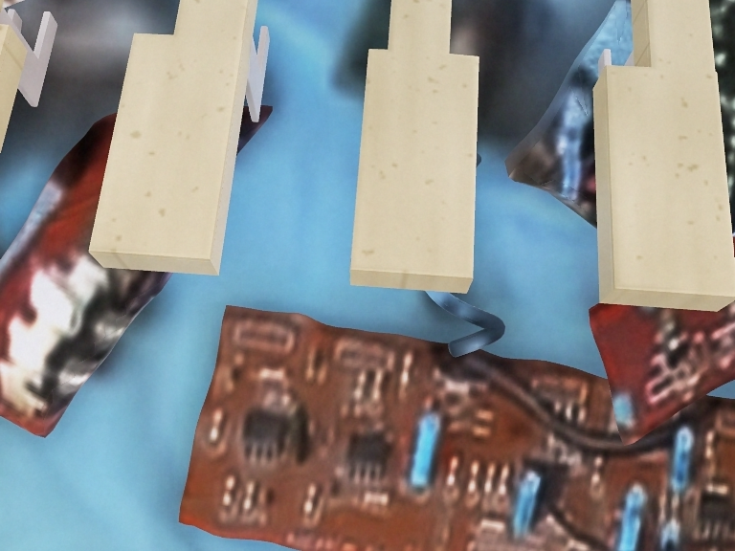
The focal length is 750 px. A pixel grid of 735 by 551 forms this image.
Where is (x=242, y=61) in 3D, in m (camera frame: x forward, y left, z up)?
(0.140, 0.023, 0.040)

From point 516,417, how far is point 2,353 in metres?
0.12

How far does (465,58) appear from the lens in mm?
138

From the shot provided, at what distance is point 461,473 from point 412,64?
0.10m

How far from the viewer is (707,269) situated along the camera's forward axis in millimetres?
125

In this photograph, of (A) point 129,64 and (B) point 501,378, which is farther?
(B) point 501,378

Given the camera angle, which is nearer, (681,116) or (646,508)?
(681,116)

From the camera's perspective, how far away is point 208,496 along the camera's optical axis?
16.8 cm

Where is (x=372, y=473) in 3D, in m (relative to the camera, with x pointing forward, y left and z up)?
(0.173, -0.001, -0.046)

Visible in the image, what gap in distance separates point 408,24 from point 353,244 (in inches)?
1.79

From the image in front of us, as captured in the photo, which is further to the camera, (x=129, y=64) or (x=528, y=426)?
(x=528, y=426)

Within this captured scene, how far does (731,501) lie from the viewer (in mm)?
185

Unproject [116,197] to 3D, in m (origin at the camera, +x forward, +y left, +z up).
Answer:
(0.128, 0.043, 0.013)

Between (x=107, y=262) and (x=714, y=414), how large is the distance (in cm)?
14.9

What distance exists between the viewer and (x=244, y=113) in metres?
0.18

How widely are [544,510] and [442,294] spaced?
5.7cm

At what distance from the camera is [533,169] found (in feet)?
0.57

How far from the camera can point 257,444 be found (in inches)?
6.71

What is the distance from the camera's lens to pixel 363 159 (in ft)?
0.43

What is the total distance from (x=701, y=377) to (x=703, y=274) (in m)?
0.06

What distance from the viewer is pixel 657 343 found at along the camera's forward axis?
0.18m
